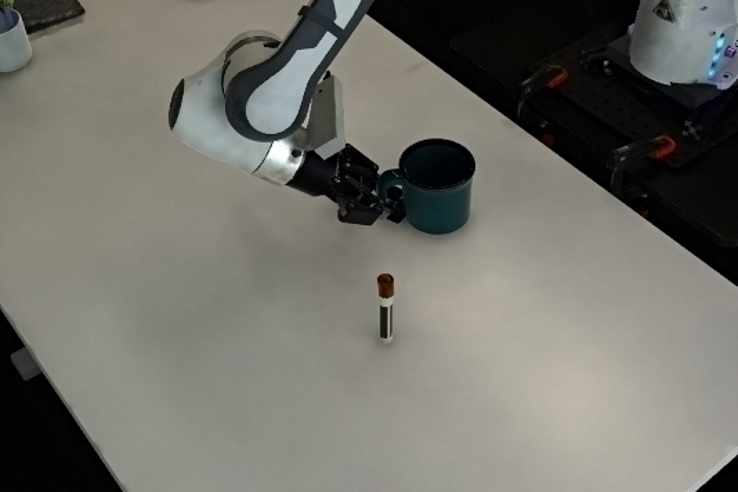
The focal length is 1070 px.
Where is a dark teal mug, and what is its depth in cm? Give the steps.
Location: (431, 188)
Endpoints: (401, 154), (469, 212)
Size in pixels = √((469 − 401)² + (212 − 154)²) = 89 px
Physical size ≈ 12.6 cm
Depth = focal length × physical size / size in pixels = 1070 × 12.6 / 89 = 151.5 cm
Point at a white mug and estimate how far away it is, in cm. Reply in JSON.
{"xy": [0, 49], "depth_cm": 179.9}
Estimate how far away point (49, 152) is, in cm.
166.9
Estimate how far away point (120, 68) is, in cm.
182.1
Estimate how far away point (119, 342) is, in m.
1.38
